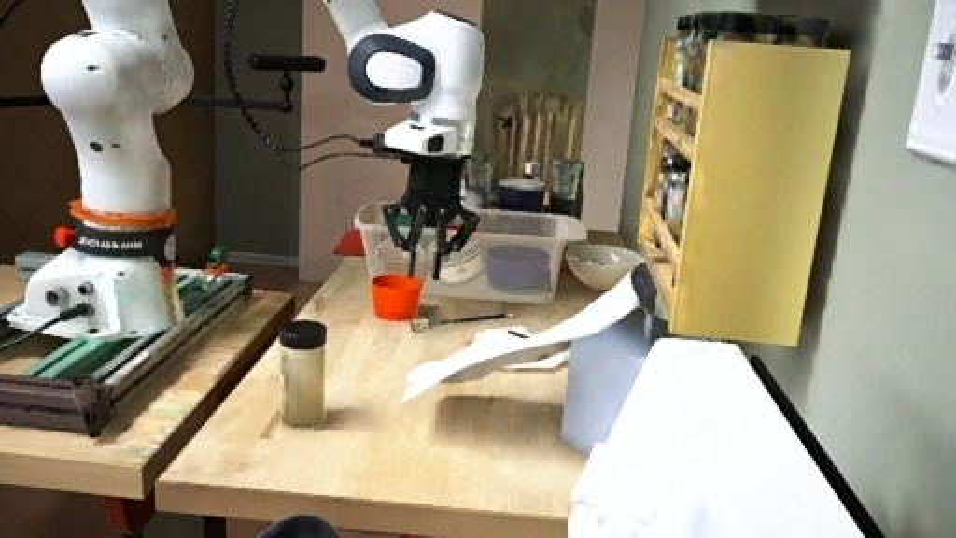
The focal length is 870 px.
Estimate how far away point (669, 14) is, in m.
1.501
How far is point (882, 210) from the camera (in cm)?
58.2
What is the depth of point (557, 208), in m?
1.567
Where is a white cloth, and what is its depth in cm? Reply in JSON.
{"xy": [426, 378], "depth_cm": 90.2}
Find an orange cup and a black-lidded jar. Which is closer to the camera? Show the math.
Orange cup: pixel (394, 294), depth ≈ 123.5 cm
Black-lidded jar: pixel (310, 385), depth ≈ 89.8 cm
Compare the depths: 89.8 < 123.5
Closer to the camera: black-lidded jar
